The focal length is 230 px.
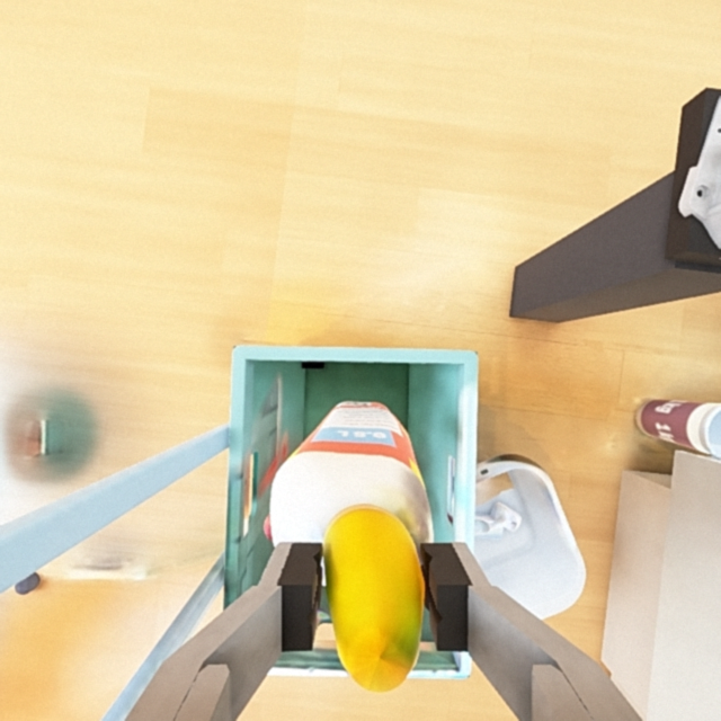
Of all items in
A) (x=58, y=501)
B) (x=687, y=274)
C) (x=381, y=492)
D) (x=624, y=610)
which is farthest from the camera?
(x=624, y=610)

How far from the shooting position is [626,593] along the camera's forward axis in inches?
23.97

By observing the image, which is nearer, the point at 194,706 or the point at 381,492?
the point at 194,706

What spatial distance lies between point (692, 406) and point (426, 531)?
88.8 cm

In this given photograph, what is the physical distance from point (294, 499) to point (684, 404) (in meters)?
0.941

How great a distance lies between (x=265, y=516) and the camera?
375 millimetres

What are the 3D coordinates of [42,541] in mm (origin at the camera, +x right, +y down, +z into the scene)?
(-156, 89, 115)

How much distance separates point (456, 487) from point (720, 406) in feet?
2.310

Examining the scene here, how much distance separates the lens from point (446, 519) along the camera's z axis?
341mm

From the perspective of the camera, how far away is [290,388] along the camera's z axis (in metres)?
0.489

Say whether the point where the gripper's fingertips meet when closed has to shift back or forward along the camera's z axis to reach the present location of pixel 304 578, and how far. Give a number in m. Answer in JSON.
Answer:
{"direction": "back", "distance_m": 0.017}

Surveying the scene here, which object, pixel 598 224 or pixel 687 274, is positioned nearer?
pixel 687 274

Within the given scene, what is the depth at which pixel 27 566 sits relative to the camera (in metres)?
0.110

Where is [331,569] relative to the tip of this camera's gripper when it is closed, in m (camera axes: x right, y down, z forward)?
(-0.012, -0.006, -0.011)

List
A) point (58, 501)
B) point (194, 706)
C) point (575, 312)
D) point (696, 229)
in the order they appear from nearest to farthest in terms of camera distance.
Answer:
point (194, 706) < point (58, 501) < point (696, 229) < point (575, 312)

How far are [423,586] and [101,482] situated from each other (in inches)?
7.82

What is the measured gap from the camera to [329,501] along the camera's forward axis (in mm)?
90

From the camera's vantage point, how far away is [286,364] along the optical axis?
46.2cm

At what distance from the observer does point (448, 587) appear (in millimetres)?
62

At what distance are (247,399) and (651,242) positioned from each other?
1.961ft

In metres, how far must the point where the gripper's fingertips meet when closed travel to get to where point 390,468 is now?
0.034

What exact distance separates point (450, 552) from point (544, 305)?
0.619 m

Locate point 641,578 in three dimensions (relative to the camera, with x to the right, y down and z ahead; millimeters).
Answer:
(699, 542, 583)

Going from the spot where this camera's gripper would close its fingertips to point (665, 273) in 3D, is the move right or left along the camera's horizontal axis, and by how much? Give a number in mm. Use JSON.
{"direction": "right", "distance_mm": 416}

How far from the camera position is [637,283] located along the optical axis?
1.188 feet

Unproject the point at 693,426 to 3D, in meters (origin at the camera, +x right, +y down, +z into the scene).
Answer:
(0.756, 0.150, 0.532)

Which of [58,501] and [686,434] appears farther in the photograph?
[686,434]
